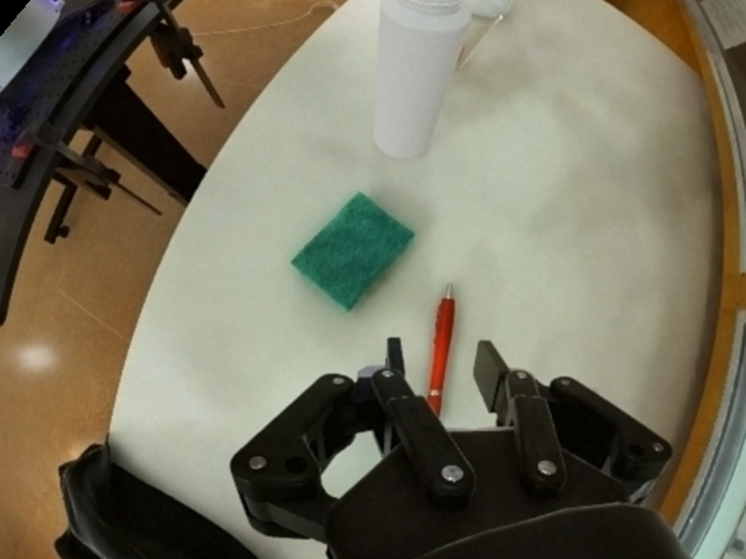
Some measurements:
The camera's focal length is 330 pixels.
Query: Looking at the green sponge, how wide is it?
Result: 5.7 centimeters.
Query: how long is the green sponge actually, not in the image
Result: 8.1 centimeters.
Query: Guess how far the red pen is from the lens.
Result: 25.8 centimeters.
